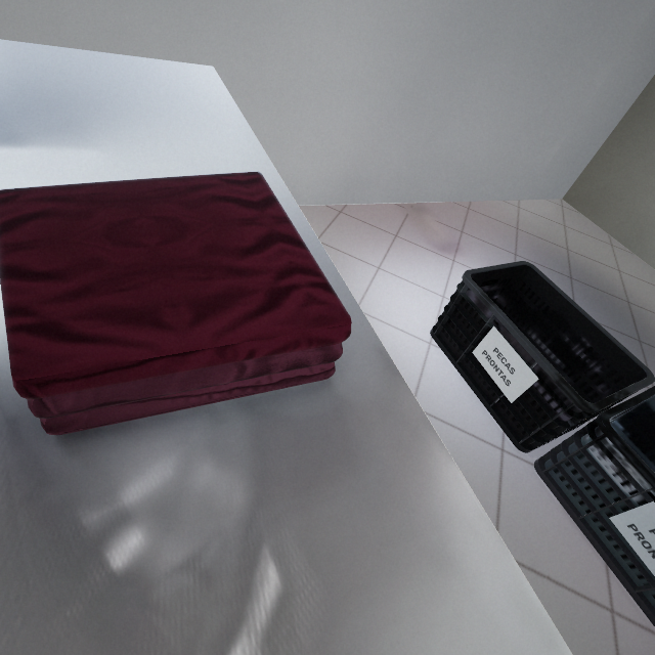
Input: The dark red folded garment at (144, 305) and the spot at pixel (607, 548): which one is nearer to the camera?
Output: the dark red folded garment at (144, 305)
Input: Report the depth value at the spot at pixel (302, 361). Measure in cm.
Output: 20 cm
Input: How far off is the spot at pixel (302, 361) from the dark red folded garment at (144, 305) (cm)?
Output: 8 cm
Input: Relative to the spot at pixel (284, 285), how far back does the spot at pixel (486, 404) sit (cm)?
Output: 106 cm
Input: Which object lies further away from the lens, the spot at pixel (104, 331) or the spot at pixel (552, 459)?
Output: the spot at pixel (552, 459)
